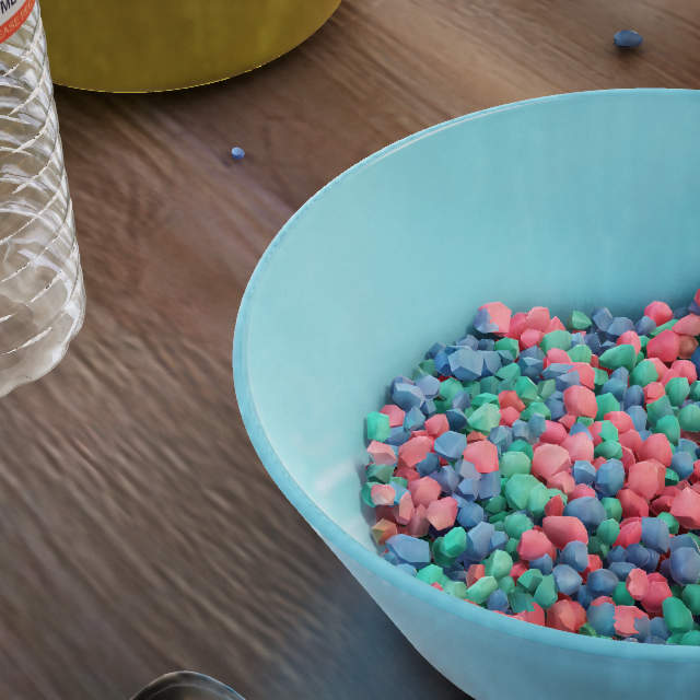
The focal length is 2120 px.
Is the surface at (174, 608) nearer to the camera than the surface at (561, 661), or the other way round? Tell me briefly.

the surface at (561, 661)

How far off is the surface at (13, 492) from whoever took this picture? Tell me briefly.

19.6 inches or so.

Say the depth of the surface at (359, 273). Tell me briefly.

It's 18.8 inches away.

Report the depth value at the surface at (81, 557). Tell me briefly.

It's about 19.0 inches away.

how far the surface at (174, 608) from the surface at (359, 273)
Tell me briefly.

My estimate is 3.4 inches.

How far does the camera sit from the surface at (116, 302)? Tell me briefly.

Roughly 21.7 inches.

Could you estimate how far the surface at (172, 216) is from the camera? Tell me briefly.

I'd estimate 22.8 inches.

